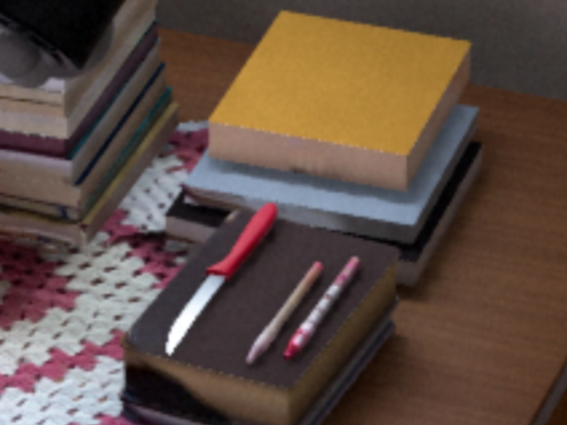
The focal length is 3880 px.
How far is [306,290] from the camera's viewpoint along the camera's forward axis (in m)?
2.971

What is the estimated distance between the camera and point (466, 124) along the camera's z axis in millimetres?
3246

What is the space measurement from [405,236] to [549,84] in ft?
1.524

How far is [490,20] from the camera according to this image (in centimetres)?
352.0

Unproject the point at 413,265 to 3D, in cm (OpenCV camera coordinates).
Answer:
(10.4, 4.3, 309.6)

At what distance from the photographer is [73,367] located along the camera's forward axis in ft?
9.884

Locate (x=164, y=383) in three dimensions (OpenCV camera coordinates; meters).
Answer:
(-0.090, 0.129, 2.918)

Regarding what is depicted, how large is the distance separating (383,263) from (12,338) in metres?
0.299

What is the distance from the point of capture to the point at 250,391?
9.472 feet

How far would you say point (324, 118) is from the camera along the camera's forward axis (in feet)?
10.437

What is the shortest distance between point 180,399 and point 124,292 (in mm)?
203

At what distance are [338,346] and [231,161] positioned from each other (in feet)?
0.956

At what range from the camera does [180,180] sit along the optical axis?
3.250m

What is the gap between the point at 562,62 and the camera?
352.0cm
